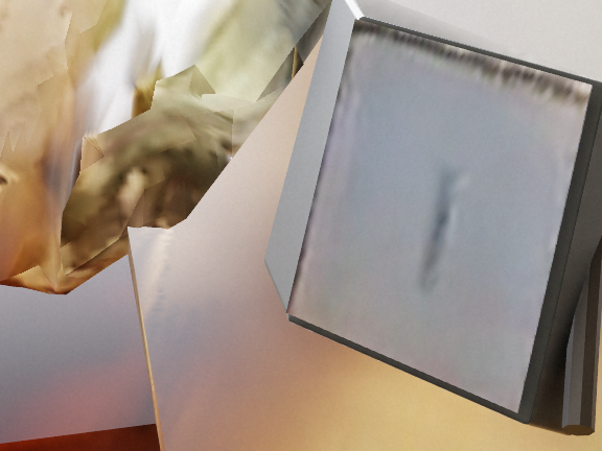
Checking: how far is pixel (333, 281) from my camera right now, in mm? ~273 mm
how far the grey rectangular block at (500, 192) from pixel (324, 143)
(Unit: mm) ~42 mm
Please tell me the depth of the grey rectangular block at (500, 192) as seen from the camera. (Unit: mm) ~259 mm
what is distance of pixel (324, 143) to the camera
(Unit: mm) ~287 mm
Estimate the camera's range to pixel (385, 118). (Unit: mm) ~275 mm
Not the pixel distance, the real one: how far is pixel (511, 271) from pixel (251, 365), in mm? ~63 mm
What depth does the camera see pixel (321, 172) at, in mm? ~280 mm
